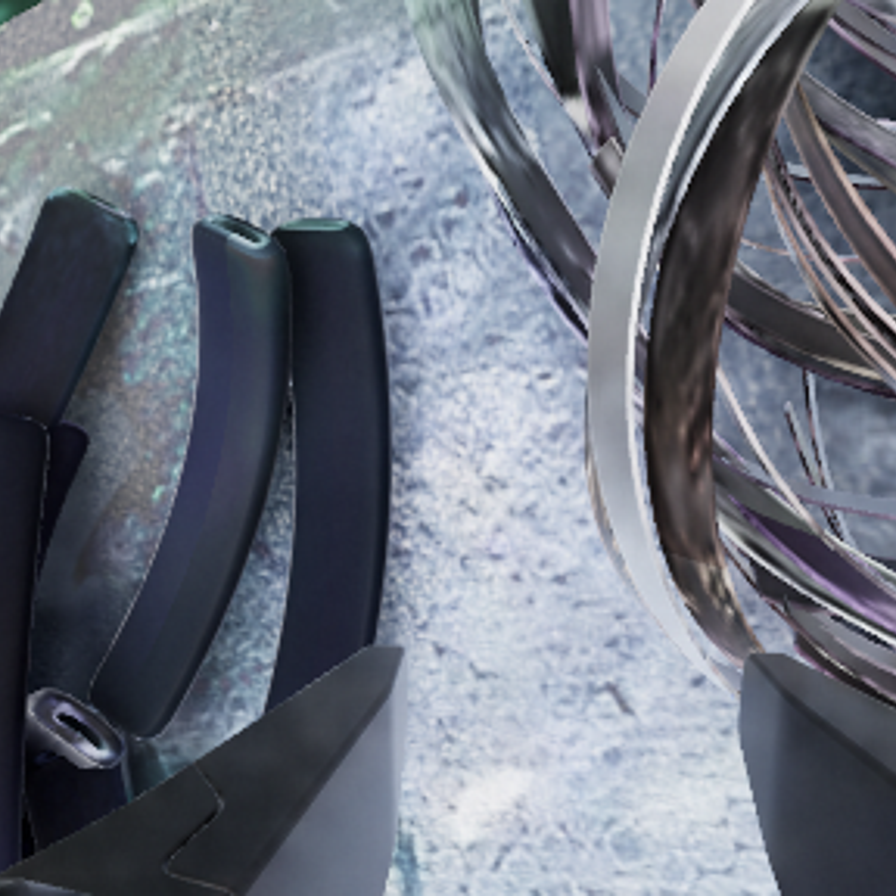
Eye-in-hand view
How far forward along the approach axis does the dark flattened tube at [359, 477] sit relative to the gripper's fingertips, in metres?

0.128

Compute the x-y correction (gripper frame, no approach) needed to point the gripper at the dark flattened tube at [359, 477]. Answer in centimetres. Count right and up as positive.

(-4.2, -1.4)

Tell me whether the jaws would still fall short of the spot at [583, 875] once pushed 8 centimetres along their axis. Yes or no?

yes

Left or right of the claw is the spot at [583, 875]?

right

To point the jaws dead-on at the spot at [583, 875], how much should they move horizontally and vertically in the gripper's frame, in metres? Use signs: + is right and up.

(0.012, -0.104)

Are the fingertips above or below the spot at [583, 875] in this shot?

above

